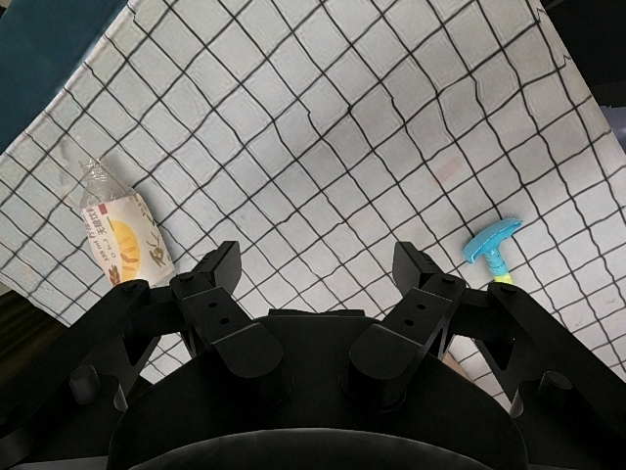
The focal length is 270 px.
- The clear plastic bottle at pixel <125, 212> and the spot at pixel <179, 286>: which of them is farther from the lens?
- The clear plastic bottle at pixel <125, 212>.
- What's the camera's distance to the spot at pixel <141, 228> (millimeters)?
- 311 mm.
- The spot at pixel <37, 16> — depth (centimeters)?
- 27.9 cm.
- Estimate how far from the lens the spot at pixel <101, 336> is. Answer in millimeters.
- 75 mm.
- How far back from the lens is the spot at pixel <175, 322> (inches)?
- 4.0 in.
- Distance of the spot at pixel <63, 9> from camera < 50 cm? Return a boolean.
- True
